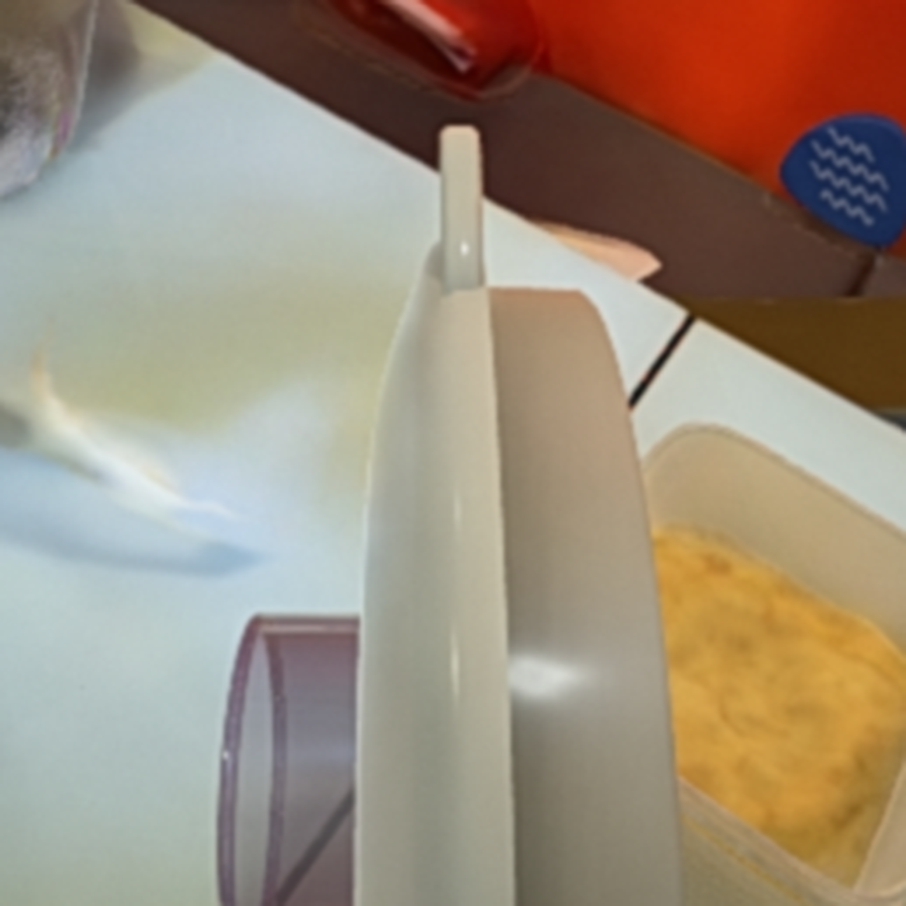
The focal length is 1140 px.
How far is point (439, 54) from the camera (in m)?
1.439
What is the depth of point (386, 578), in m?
0.099
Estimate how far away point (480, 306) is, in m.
0.110
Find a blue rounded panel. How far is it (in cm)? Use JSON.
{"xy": [865, 152], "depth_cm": 135.0}
